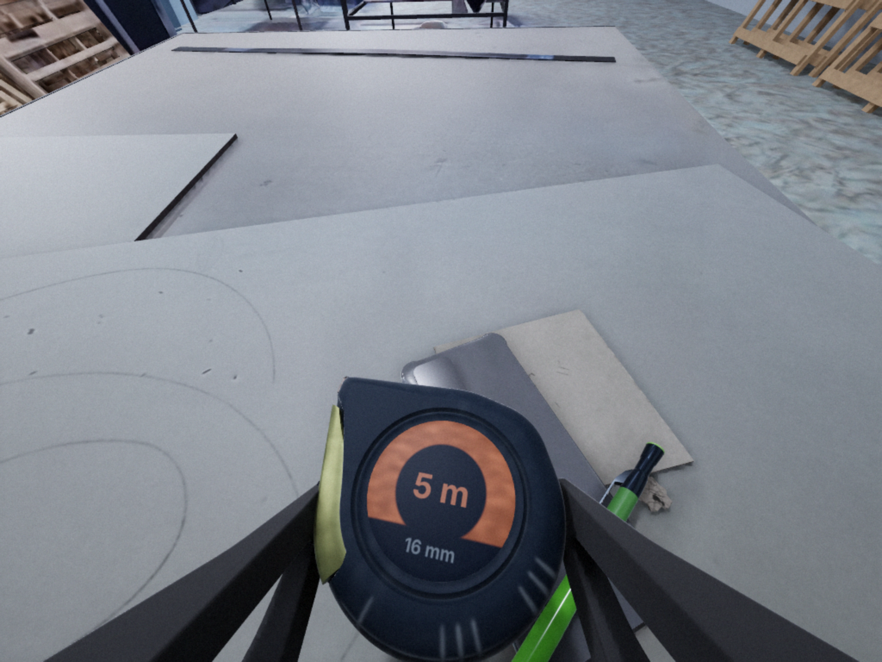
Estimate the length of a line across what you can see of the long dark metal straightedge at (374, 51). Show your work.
Real size ≈ 105.9 cm
Edges: (177, 47), (614, 58)
Size in the image = √((614 − 177)² + (58 − 47)²) = 437 px
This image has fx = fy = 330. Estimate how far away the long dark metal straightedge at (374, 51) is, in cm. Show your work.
Depth = focal length × real size ÷ size in the image = 330 × 105.9 ÷ 437 = 80.0 cm
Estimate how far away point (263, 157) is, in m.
0.470
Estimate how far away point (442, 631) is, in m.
0.068
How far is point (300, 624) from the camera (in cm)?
7.9
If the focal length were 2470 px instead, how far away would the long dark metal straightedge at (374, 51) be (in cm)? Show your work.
Depth = focal length × real size ÷ size in the image = 2470 × 105.9 ÷ 437 = 598.6 cm
